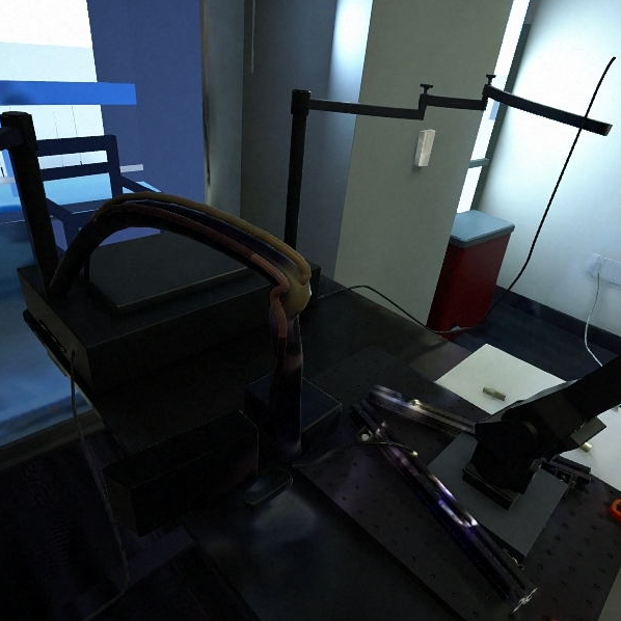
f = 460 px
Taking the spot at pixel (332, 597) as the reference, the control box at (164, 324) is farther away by 0.26 m.
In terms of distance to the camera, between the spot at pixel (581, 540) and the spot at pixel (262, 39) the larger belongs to the spot at pixel (262, 39).
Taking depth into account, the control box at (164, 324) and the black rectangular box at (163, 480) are 0.30 m apart.
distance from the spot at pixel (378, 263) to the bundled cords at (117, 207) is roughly 1.23 m
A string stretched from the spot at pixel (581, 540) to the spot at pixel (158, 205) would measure 0.62 m.
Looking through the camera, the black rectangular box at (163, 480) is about 0.49 m away.
